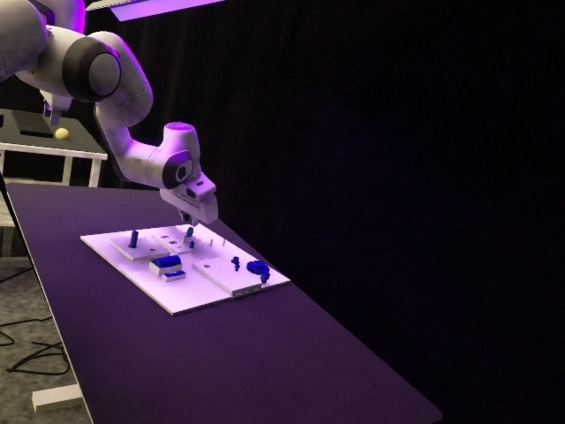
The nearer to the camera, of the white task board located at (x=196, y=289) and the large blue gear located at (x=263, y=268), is the white task board.
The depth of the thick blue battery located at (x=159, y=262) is 1.12 m.
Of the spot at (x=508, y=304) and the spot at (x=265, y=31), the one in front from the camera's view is the spot at (x=508, y=304).
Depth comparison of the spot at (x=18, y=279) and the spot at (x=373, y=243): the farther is the spot at (x=18, y=279).
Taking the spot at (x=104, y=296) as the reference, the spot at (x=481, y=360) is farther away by 0.26 m.
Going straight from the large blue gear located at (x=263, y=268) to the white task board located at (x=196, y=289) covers 0.23 m.
